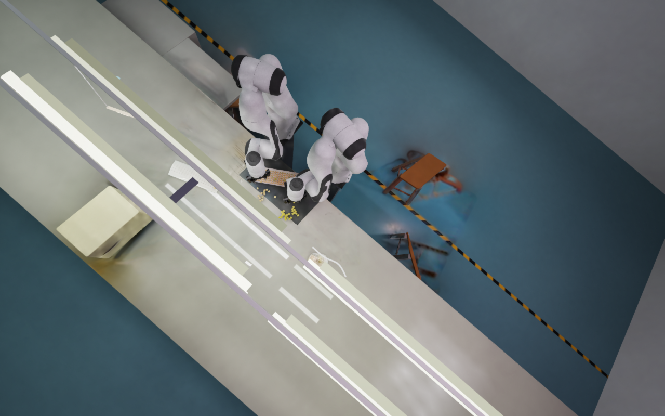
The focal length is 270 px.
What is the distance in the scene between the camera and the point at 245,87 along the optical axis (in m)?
1.070

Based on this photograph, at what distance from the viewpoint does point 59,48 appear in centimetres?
95.6

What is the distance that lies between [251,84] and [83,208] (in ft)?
3.448

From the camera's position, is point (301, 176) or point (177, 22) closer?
point (301, 176)

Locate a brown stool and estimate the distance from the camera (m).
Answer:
(415, 172), 2.191 m

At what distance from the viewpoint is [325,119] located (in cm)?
105.4

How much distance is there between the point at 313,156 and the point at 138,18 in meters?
1.825

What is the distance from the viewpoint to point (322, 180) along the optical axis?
1.218 m

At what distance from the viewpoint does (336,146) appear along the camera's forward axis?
1.079 m

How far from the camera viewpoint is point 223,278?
0.882 metres

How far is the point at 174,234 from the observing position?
887 millimetres

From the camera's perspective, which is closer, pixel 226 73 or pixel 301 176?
pixel 301 176

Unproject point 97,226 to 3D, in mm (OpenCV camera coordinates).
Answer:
(-1140, 92, 1318)

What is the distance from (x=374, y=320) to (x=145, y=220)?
1300 mm

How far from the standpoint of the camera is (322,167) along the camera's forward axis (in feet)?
3.756

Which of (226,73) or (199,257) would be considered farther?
(226,73)

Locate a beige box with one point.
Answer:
[124, 218]

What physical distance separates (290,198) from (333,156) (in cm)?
43.6

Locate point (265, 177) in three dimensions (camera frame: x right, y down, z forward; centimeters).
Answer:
(-39.5, -17.9, 159.7)
